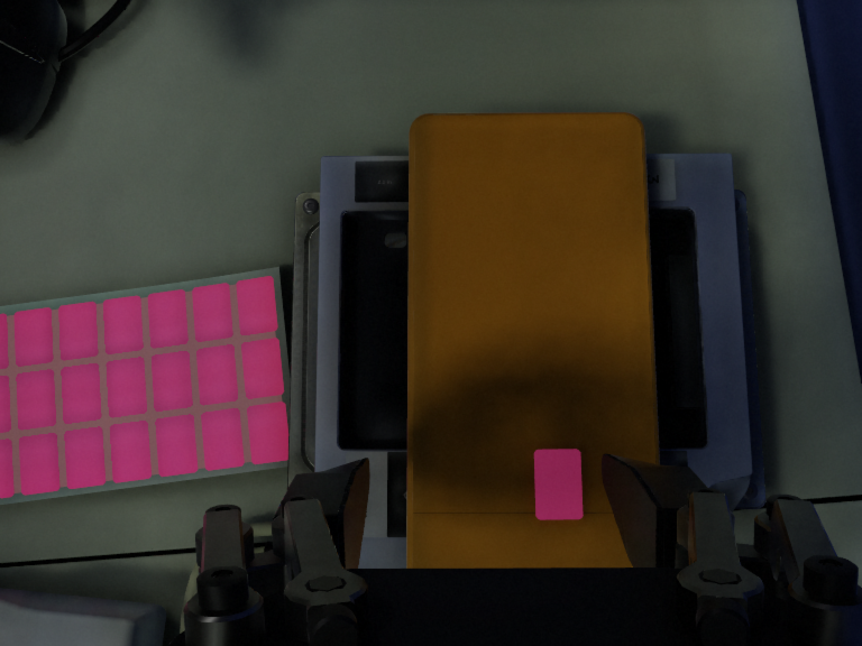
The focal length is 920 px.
Tell me the horizontal and vertical moves to align the end effector with point [836, 159]. (in metres)
Roughly 0.131 m right and 0.081 m up.
Give the lateral move that would center the gripper on the pink label at [564, 469]. (in metres)
Maybe 0.022 m right.
Give the along-axis distance from the fingertip plane to the pink label at [564, 469]. (in metres)
The pink label at [564, 469] is 0.017 m ahead.
How deep is point [550, 542] relative to the fingertips, in the gripper's pointing direction? (in metres)
Point [550, 542]: 0.012 m.
